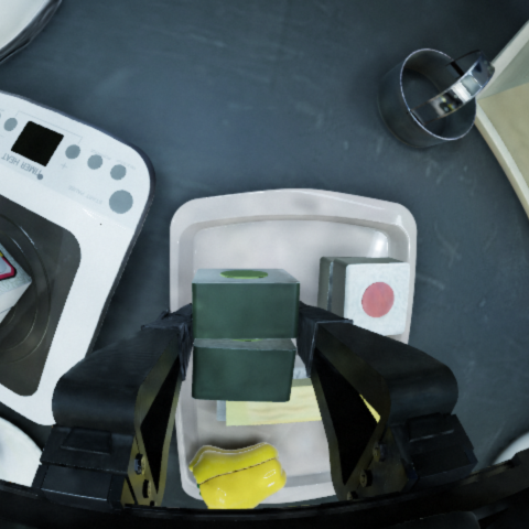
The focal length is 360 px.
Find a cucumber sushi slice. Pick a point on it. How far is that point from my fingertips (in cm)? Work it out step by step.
Where the fingertips would meet: at (241, 310), depth ≈ 14.7 cm
Cucumber sushi slice: at (260, 310), depth ≈ 11.9 cm
Forward = object depth - fingertip depth = 11.9 - 14.7 = -2.8 cm
Right of the fingertips ≈ 0.4 cm
Down from the fingertips ≈ -0.4 cm
Total distance = sqrt(forward^2 + right^2 + down^2) = sqrt((-2.8)^2 + 0.4^2 + (-0.4)^2) = 2.9 cm
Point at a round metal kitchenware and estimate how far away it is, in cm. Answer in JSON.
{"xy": [454, 73], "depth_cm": 16.4}
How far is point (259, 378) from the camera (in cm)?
12.3
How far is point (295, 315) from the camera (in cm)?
12.0
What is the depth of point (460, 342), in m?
0.218
